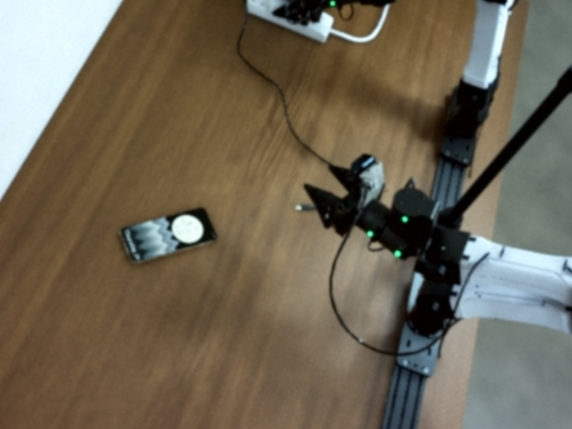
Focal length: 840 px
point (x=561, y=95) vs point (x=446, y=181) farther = point (x=446, y=181)
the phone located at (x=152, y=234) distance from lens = 1.48 m
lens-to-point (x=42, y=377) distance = 1.31 m
